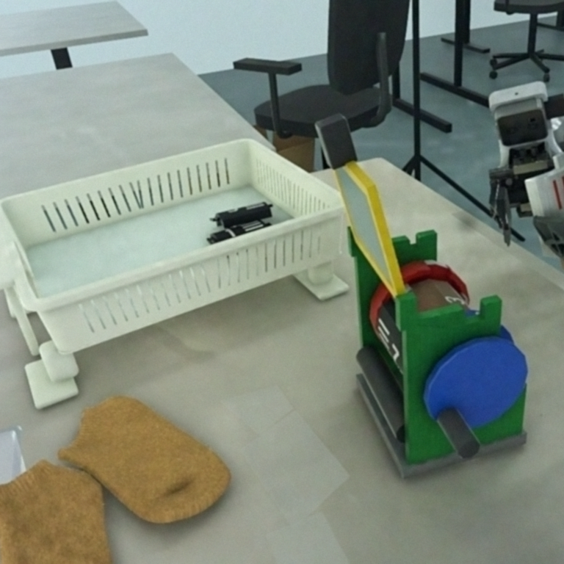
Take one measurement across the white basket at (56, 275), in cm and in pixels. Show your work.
True span: about 35.5 cm
Opposite edges: (9, 308), (328, 185)
Span in the image = sqrt((328 - 9)^2 + (308 - 185)^2) = 342 px
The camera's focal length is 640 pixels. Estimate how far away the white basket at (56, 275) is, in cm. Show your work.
Depth = focal length * true span / span in the image = 640 * 35.5 / 342 = 66.4 cm
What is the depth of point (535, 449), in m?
0.51
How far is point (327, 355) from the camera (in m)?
0.63
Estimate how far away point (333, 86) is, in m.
2.18
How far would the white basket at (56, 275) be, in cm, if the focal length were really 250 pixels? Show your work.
Depth = focal length * true span / span in the image = 250 * 35.5 / 342 = 26.0 cm
